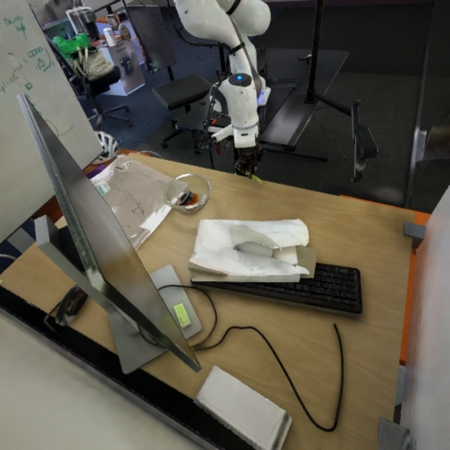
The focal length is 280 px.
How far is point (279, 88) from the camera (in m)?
1.47
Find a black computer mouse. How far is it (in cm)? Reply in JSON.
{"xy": [67, 309], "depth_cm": 79.0}
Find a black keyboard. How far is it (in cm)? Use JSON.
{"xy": [337, 279], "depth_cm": 74.6}
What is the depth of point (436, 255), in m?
0.72
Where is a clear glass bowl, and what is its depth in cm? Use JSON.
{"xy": [206, 187], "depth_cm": 102.3}
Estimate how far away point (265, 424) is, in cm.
53.7
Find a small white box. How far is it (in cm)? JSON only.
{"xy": [263, 423], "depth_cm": 53.8}
